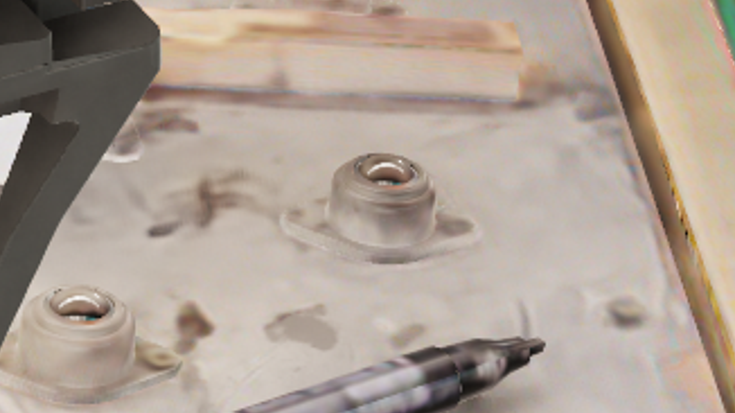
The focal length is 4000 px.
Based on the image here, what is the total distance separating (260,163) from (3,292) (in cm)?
25.4

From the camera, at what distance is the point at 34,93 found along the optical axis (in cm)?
67.8

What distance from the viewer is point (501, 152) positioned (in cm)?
98.6

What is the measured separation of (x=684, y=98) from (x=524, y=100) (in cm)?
5.7

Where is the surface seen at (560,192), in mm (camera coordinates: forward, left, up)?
(972, -47, 3)

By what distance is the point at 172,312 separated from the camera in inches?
35.62

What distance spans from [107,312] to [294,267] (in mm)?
69

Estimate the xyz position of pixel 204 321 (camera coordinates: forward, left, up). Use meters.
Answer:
(0.903, 0.037, -0.026)

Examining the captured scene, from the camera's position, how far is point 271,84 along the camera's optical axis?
3.272ft

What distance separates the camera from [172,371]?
880 millimetres

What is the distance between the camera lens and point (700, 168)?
101.5 cm

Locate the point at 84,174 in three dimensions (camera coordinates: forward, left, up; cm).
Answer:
(70.6, 5.0, 0.6)

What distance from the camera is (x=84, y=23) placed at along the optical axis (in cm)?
69.1

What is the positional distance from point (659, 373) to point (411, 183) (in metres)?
0.08

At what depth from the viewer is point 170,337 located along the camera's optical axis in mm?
895

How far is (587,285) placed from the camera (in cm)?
93.5

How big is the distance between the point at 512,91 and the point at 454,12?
0.165ft
